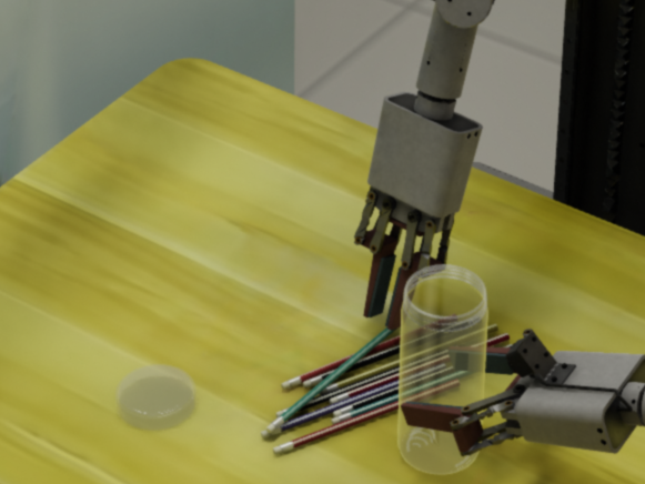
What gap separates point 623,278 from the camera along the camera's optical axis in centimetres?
198.3

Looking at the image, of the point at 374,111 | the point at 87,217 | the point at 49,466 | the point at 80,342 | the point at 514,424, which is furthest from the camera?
the point at 374,111

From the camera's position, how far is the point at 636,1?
2220mm

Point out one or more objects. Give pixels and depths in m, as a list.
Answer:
- purple pencil [368, 394]: 1.858 m
- red pencil [313, 435]: 1.820 m
- clear plastic jar lid [174, 394]: 1.853 m
- teal pencil [333, 377]: 1.867 m

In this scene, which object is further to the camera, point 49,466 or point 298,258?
point 298,258

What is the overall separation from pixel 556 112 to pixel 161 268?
1551 millimetres

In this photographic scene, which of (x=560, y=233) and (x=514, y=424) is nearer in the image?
(x=514, y=424)

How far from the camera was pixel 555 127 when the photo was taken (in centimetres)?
341.5

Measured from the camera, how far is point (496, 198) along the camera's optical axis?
81.94 inches

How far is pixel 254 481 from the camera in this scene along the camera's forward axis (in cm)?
178.9

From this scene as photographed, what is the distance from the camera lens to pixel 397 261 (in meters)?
2.009

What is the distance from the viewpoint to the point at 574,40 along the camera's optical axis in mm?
2252

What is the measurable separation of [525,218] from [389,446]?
342 mm

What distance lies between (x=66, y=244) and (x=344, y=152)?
0.998ft

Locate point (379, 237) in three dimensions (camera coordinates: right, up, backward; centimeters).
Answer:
(5.0, 0.4, -186.6)

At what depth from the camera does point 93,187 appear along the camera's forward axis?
2.109m

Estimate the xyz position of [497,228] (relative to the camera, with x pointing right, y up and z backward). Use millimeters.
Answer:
(170, 13, -2045)

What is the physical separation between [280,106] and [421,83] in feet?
1.410
